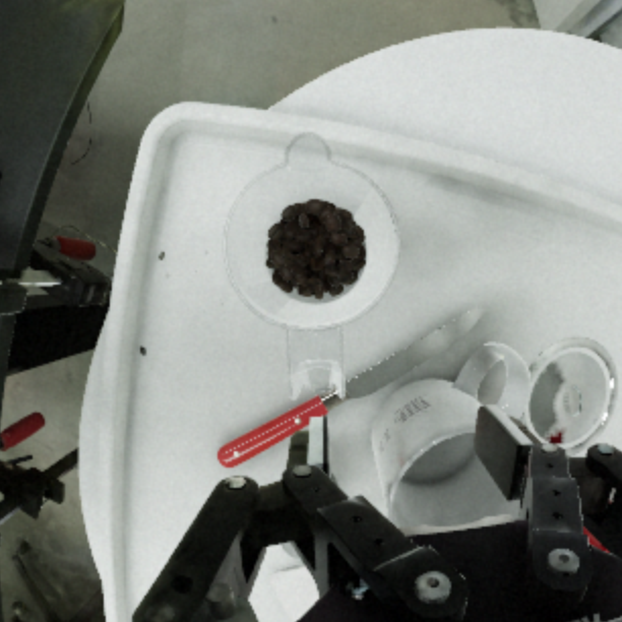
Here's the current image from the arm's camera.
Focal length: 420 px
the clear container at x=305, y=360 compared to the red handled knife at x=362, y=383, nearer - The clear container.
range to the spot at pixel x=427, y=372 - 28.0 cm.
the spot at pixel x=415, y=198 depth estimate - 27.1 cm.
true distance the clear container at x=305, y=360 to the red handled knife at x=362, y=383 - 8.6 cm.
